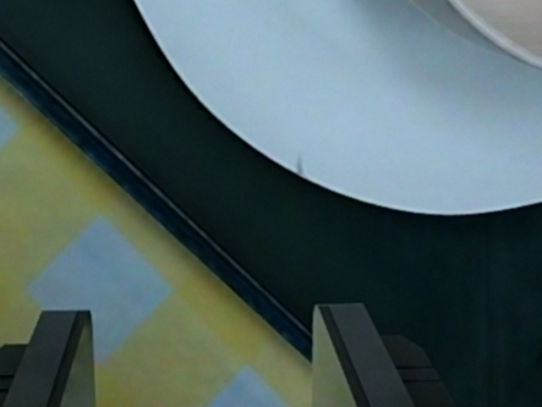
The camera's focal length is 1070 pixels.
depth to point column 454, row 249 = 29.2 centimetres
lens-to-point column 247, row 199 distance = 26.7 centimetres
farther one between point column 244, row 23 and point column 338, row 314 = point column 244, row 23
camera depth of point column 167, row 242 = 26.7 centimetres
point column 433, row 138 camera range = 27.5 centimetres
